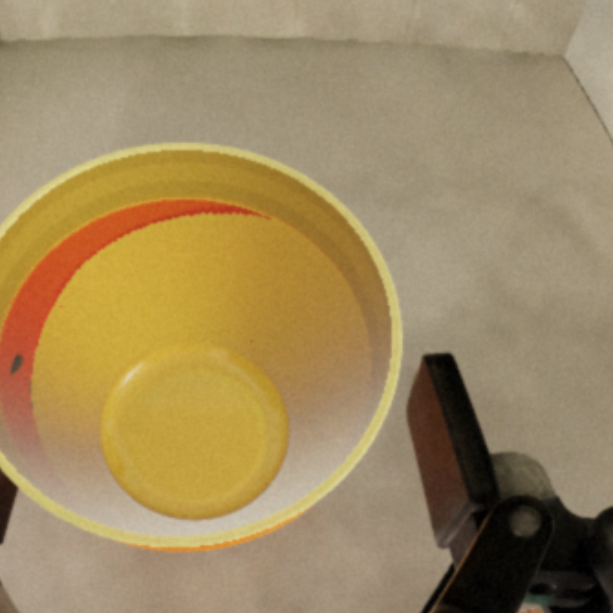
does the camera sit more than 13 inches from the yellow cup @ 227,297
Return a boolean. False
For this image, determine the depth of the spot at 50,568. 6.0 inches.
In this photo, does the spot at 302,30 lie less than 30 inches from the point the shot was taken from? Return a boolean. True
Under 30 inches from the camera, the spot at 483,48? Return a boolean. True
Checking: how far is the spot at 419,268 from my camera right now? 8.8 inches.
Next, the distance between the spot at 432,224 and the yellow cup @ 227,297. 4.6 inches.
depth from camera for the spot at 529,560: 3.2 inches.
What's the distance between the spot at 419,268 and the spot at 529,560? 6.0 inches.
